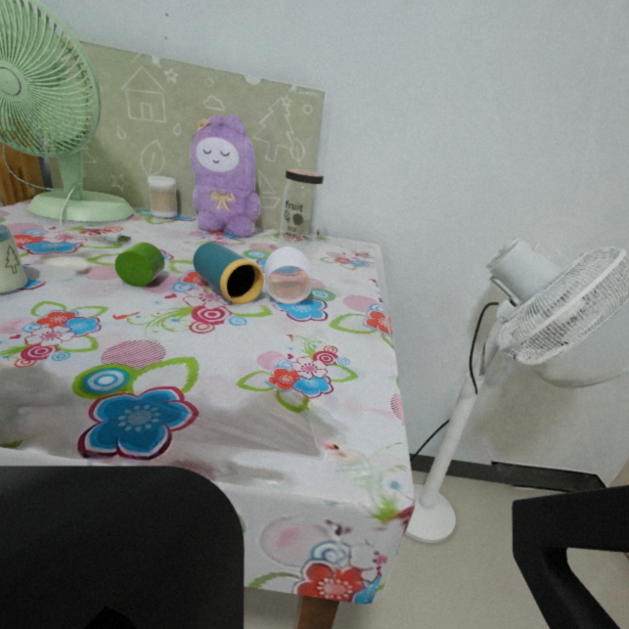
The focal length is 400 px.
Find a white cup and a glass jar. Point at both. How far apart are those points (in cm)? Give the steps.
White cup: at (288, 286), depth ≈ 57.5 cm
Glass jar: at (295, 203), depth ≈ 77.6 cm
Difference in the image plane ≈ 19.3 cm
Depth difference = 77.6 − 57.5 = 20.1 cm
Total distance = √(difference in the image plane² + depth difference²) = √(19.3² + 20.1²) = 27.9 cm
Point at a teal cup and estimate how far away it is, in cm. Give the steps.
Pixel: (239, 290)
Opposite edges: (200, 246), (258, 295)
Apparent size = √((258 − 200)² + (295 − 246)²) = 76 px
Actual size ≈ 11.4 cm
Depth = focal length × actual size / apparent size = 400 × 11.4 / 76 = 60.0 cm
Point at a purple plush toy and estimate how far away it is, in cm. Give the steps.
Pixel: (227, 172)
Opposite edges: (194, 178), (254, 175)
Apparent size = √((254 − 194)² + (178 − 175)²) = 60 px
Actual size ≈ 12.0 cm
Depth = focal length × actual size / apparent size = 400 × 12.0 / 60 = 80.0 cm
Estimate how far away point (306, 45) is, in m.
0.804
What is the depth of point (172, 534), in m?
0.022
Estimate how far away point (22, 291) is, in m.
0.511
